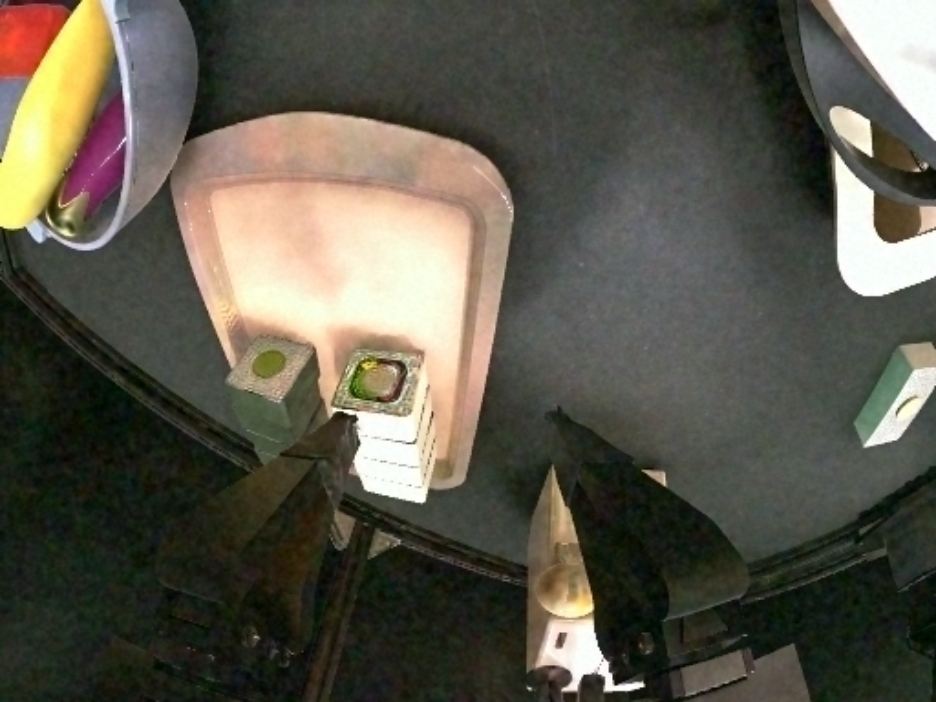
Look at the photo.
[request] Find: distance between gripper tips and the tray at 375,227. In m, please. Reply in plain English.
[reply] Distance is 0.077 m.
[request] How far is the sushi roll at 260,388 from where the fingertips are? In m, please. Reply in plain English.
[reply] 0.099 m, roughly.
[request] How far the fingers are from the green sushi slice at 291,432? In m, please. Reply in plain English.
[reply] Roughly 0.102 m.
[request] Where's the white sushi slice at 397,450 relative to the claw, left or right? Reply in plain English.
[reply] Should be left.
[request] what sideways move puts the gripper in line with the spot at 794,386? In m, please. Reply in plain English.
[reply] Estimate: 0.180 m right.
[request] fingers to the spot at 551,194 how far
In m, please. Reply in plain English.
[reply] The gap is 0.084 m.
